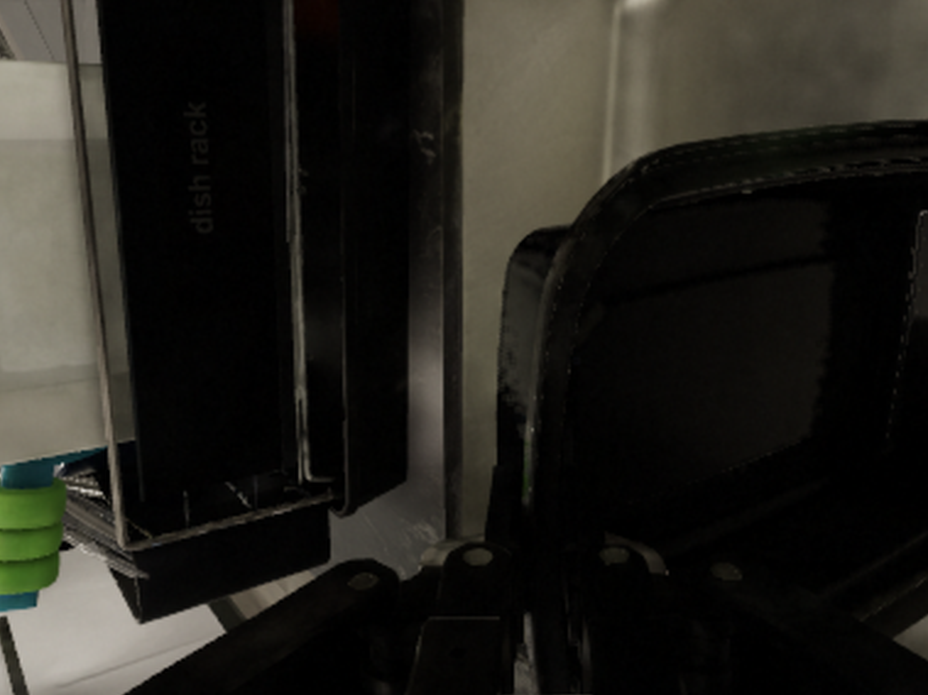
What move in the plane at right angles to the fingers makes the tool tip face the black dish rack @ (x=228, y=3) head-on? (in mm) Left: 151 millimetres, up: 132 millimetres
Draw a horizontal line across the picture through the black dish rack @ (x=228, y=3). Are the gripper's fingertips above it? No
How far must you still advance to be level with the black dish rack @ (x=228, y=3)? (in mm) Roughly 250 millimetres
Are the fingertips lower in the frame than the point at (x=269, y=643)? No
